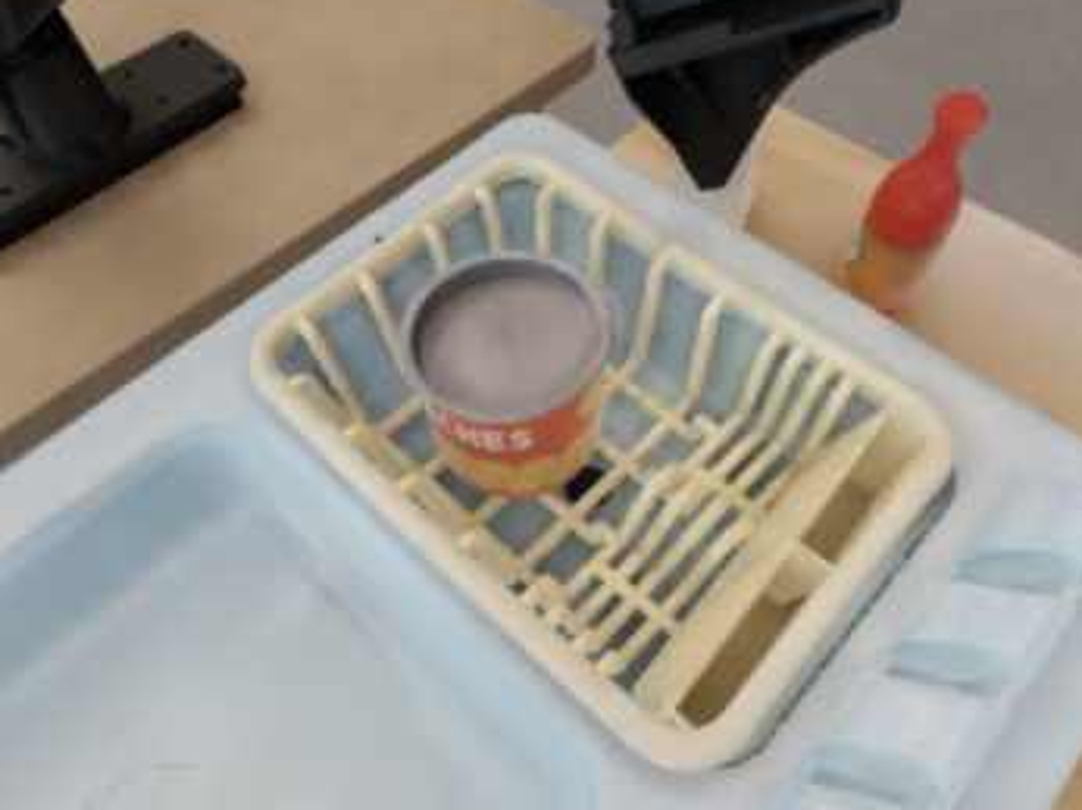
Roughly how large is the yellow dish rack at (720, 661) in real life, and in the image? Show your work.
Real size ≈ 18.3 cm
Edge pixels: (360, 257), (837, 618)
Size in pixels = √((837 − 360)² + (618 − 257)²) = 598 px
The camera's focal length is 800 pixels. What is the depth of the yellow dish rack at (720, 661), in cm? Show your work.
Depth = focal length × real size ÷ size in pixels = 800 × 18.3 ÷ 598 = 24.5 cm
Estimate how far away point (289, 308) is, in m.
0.260
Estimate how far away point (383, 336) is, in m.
0.294
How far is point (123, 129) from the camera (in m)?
0.460
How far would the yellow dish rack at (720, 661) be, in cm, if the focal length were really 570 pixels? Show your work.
Depth = focal length × real size ÷ size in pixels = 570 × 18.3 ÷ 598 = 17.4 cm
